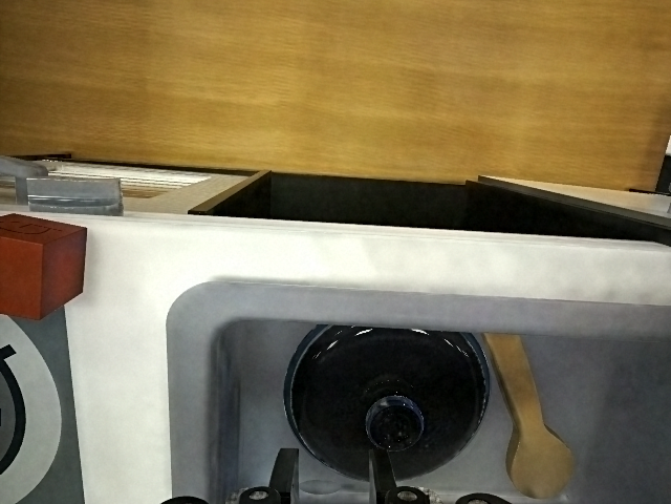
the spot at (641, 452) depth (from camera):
9 inches
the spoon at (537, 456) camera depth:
10 inches
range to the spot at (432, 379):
9 inches
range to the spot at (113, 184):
8 inches
